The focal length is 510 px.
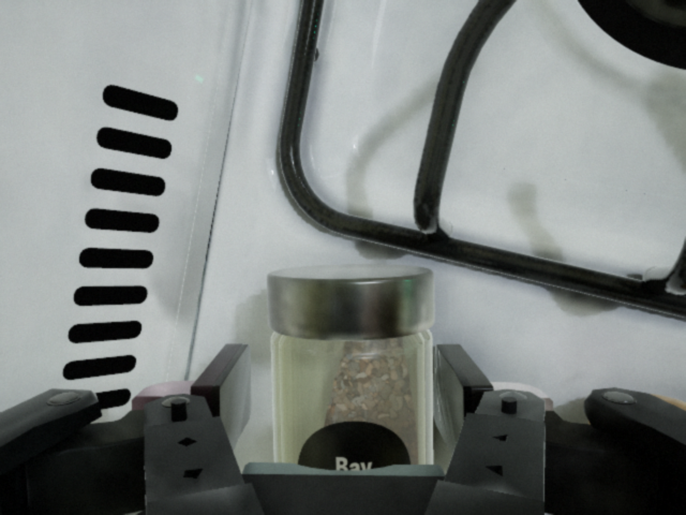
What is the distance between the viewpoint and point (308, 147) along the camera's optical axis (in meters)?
0.171

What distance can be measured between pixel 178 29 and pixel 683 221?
0.501ft

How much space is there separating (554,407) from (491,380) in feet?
0.058

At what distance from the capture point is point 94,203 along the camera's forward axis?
0.137 metres

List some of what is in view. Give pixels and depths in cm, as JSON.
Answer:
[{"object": "stove grate", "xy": [482, 19], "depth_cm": 11.3}]

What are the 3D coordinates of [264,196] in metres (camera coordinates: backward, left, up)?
(-0.167, 0.026, 0.020)

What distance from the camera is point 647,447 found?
3.34 inches

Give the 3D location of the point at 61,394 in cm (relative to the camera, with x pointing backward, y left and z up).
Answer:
(-9.6, 5.3, -2.6)

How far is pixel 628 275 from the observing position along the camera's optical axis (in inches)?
5.48

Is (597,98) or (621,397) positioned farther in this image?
(597,98)

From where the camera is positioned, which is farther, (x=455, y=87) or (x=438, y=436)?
(x=438, y=436)

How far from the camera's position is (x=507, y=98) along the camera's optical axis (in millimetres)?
162

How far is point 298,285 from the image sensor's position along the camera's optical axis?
4.58 inches

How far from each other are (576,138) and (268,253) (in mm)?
102

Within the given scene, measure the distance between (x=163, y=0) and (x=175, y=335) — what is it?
0.100m

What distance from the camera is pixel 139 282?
15.1 cm

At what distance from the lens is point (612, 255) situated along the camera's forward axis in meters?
0.143
